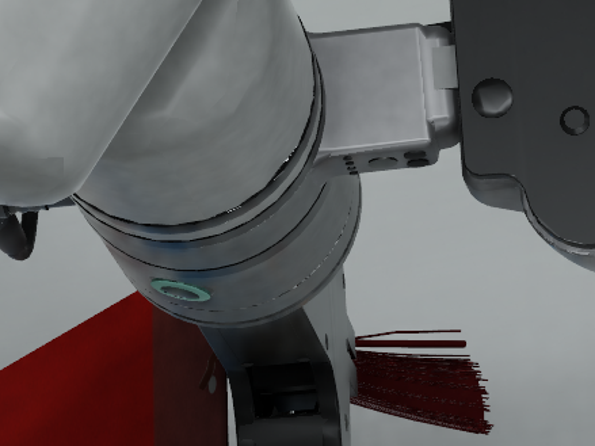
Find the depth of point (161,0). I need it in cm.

66.5

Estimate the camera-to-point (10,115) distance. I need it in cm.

65.1

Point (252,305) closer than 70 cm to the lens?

No

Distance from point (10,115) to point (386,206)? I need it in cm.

56.8

